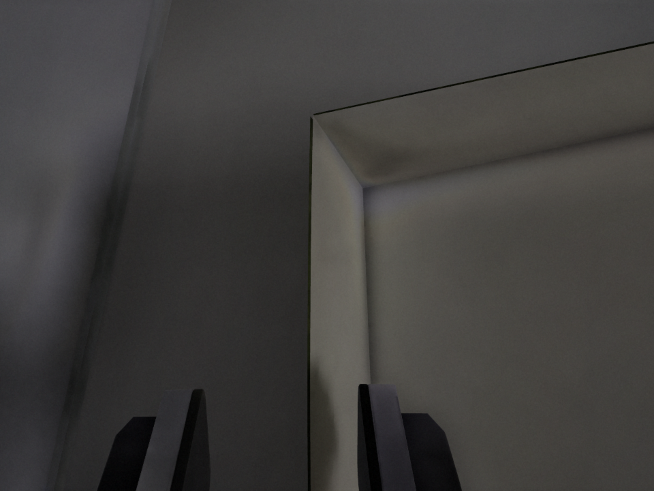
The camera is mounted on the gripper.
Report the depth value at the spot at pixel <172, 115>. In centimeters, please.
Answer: About 34cm
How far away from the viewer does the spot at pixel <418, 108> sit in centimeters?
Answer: About 15cm
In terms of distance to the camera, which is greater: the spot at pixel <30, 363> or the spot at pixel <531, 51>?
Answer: The spot at pixel <30, 363>
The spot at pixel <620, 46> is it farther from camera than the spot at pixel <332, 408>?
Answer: Yes
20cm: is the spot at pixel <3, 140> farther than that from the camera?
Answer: Yes
